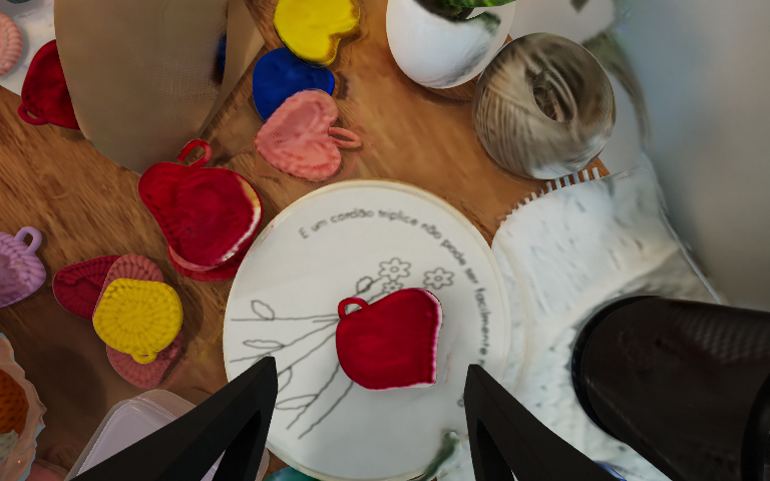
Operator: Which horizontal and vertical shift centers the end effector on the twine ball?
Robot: 75 millimetres right; 67 millimetres up.
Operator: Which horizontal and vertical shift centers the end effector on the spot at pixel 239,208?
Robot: 72 millimetres left; 26 millimetres up.
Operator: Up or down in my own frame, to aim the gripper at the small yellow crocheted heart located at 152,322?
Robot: Down.
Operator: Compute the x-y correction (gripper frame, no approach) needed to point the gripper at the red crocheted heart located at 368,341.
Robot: 5 millimetres left; 35 millimetres down.
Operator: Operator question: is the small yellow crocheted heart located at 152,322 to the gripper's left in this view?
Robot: Yes.
